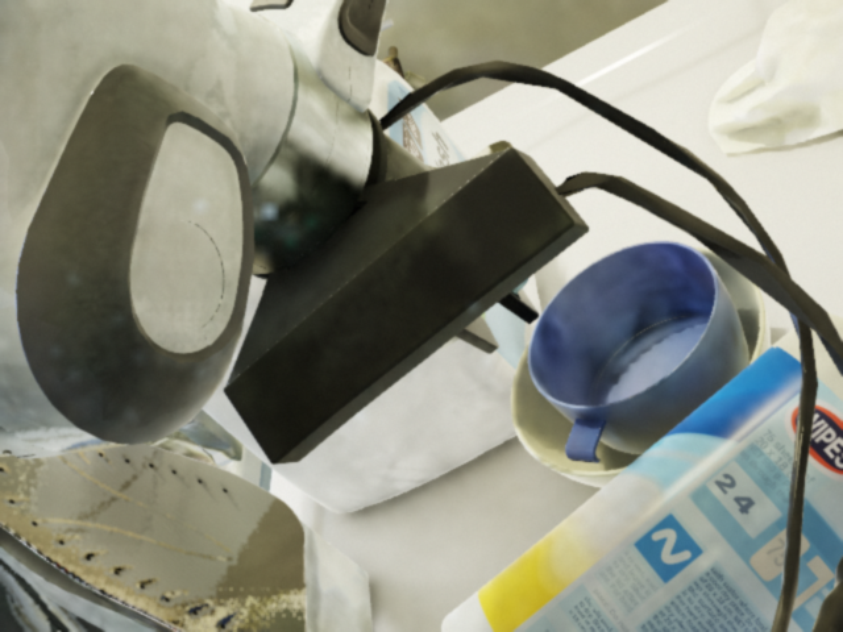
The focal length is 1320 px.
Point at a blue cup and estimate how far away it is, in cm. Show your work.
Position in the image: (644, 354)
Opposite edges: (543, 394), (732, 300)
Size in pixels = sqrt((732 - 543)**2 + (394 - 300)**2) = 211 px
Physical size ~ 10.7 cm
Depth = focal length * physical size / size in pixels = 1320 * 10.7 / 211 = 66.9 cm
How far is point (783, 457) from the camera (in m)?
0.508
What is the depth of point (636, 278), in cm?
70.4
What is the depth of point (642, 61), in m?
0.920
